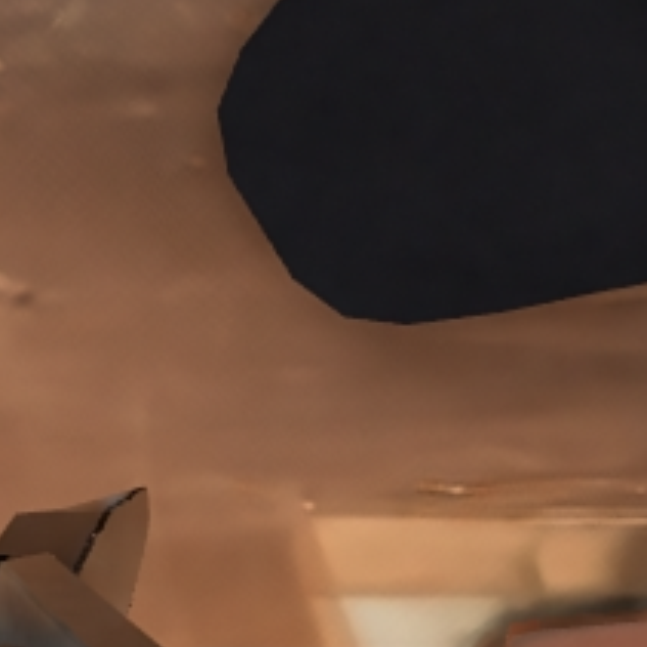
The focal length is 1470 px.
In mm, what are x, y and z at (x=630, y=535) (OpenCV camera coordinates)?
(64, 44, 307)

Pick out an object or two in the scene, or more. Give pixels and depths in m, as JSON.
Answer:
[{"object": "black fabric cutout", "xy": [578, 35], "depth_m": 0.270}]

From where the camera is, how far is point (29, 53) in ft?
0.916

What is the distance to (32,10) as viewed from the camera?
27.6cm

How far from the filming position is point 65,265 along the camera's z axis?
11.54 inches

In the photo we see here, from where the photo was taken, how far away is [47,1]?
27.6cm

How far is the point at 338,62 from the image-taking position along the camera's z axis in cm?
27.4

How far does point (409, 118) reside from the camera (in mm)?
277

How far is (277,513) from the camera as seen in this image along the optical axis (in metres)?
0.309

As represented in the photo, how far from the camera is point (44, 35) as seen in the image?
0.278m

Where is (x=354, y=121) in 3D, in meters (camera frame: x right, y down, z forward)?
(0.006, -0.039, 0.278)
